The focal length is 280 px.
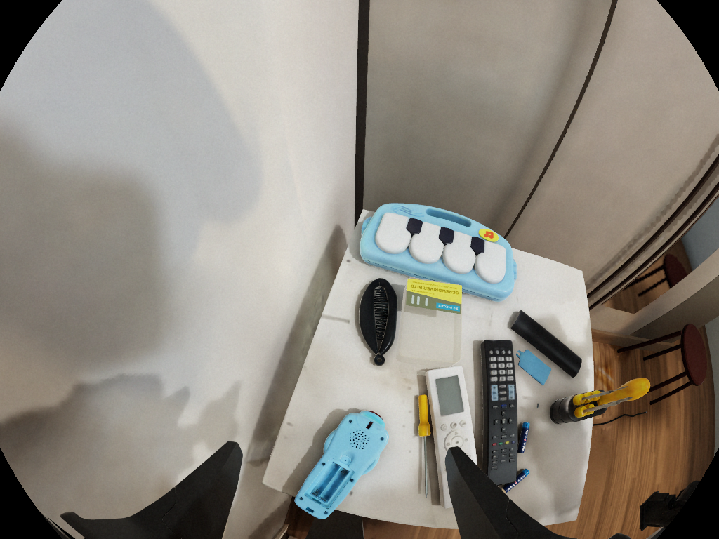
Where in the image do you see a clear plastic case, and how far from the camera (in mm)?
(430, 323), 357 mm

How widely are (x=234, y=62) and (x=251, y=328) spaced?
0.930 ft

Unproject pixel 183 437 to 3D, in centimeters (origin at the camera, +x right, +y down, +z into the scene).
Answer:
(-16.7, 15.9, 19.1)

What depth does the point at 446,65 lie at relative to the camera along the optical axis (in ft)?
1.208

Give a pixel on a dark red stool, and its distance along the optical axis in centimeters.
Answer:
(649, 357), 91.9 centimeters

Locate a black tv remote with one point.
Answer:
[495,459]

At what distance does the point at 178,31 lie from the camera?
96 millimetres

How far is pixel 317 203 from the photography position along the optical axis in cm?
44.2

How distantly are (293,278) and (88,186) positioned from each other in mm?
349

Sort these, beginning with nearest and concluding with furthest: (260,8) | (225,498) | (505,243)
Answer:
(225,498), (260,8), (505,243)

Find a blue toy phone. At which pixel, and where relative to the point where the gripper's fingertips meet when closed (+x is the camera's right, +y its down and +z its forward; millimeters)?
(322, 489), offset (-37, 187, 163)

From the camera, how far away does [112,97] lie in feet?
0.262

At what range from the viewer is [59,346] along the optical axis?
3.02 inches

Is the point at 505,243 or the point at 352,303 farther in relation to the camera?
the point at 505,243

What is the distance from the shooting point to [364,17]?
32.3 centimetres

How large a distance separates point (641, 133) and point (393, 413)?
2.298 ft

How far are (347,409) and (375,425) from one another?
51 mm

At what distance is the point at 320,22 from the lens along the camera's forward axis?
23.9cm

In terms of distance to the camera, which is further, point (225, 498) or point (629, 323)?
point (629, 323)

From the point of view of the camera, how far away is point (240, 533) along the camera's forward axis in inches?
12.73

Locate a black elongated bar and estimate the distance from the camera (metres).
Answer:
(539, 333), 0.370 metres

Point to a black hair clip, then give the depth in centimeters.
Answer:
[366, 300], 40.0 centimeters

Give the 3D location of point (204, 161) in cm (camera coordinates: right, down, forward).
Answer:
(-11.4, -8.0, 17.2)
